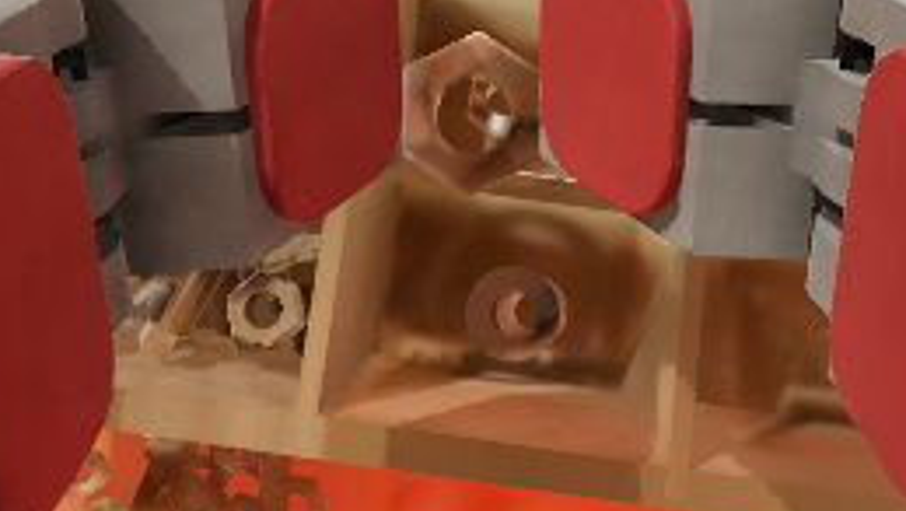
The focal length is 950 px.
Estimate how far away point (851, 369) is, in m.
0.077
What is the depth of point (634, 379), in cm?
19.2
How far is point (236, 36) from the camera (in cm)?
9.8
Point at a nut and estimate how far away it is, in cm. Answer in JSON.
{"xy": [421, 110], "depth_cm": 14.2}
